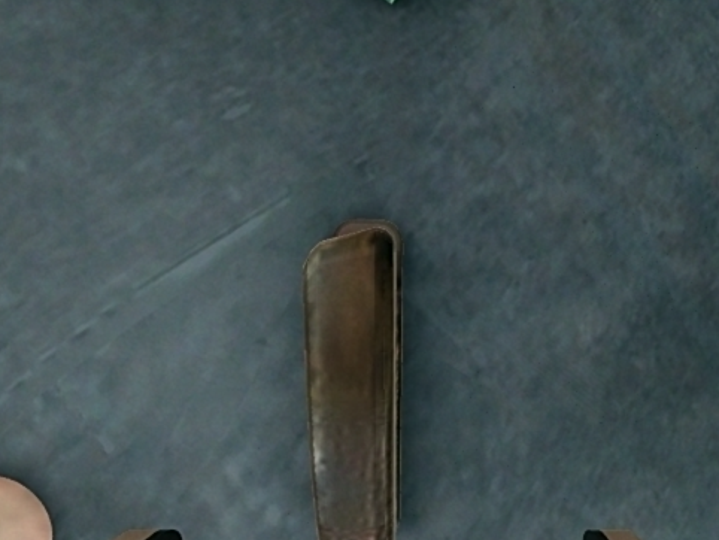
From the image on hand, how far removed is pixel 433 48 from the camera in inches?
6.87

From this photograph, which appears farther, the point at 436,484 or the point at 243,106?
the point at 243,106

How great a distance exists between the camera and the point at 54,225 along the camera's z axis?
0.620ft

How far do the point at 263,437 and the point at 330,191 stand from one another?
0.105 m

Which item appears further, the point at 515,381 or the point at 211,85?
the point at 211,85

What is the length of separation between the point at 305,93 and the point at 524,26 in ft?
0.309

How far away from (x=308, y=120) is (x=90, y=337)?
0.125 m

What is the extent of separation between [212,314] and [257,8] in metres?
0.124

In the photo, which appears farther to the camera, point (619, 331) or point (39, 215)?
point (39, 215)

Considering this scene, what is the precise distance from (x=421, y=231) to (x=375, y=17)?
3.47 inches

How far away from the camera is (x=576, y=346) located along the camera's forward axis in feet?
0.495

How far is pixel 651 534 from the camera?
136 mm

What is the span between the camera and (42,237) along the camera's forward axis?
0.189 m

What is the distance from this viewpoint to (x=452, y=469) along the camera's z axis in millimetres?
153

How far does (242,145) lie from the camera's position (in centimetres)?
18.2

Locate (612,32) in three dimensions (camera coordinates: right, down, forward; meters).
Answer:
(0.108, -0.097, 0.164)

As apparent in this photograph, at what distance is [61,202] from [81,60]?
5.6cm

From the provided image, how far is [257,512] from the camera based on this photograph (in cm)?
16.3

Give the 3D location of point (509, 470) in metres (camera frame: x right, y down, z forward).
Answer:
(0.065, 0.086, 0.149)

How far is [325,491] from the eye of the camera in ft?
0.380

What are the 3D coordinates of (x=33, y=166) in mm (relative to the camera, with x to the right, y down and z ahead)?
(-123, -36, 193)
